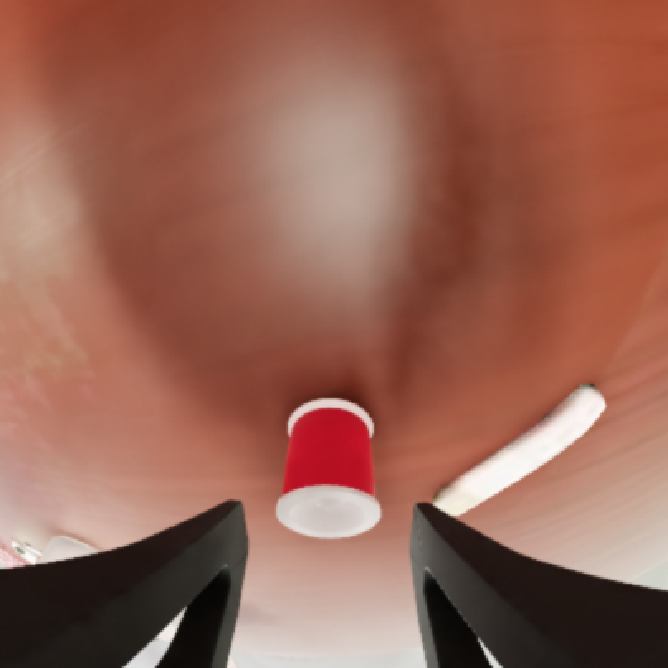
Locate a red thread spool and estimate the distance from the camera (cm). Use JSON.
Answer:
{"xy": [343, 473], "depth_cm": 7.6}

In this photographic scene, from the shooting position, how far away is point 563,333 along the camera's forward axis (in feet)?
0.278

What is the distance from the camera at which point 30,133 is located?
0.189ft

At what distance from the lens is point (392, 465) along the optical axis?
0.111m

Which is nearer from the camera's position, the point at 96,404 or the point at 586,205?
the point at 586,205

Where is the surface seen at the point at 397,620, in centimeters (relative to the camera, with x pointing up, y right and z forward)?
(-22.7, 4.6, 23.4)

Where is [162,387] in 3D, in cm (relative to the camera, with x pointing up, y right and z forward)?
(-1.6, -4.6, 9.6)

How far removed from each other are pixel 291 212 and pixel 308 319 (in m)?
0.024

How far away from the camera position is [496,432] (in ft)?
0.341

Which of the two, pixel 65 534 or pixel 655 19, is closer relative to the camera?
pixel 655 19

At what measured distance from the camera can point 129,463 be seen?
0.118 meters

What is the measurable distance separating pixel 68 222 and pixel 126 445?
3.03 inches

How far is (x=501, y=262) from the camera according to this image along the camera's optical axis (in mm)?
74

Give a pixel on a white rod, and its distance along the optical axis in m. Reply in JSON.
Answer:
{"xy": [586, 409], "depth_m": 0.093}

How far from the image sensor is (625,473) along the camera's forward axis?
0.425 feet

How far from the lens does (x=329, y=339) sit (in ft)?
0.279

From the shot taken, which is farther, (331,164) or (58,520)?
(58,520)

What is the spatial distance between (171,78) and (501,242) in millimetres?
74

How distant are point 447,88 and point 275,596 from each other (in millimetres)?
255
